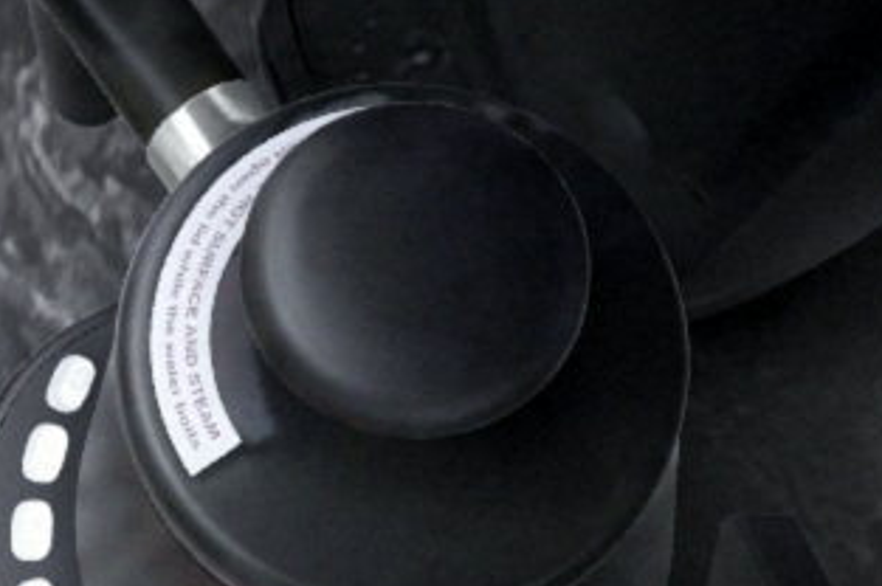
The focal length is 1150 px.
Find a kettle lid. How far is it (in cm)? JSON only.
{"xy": [491, 415], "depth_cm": 11.5}
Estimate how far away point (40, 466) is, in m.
0.313
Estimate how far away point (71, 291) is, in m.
0.354
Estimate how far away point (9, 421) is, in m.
0.316
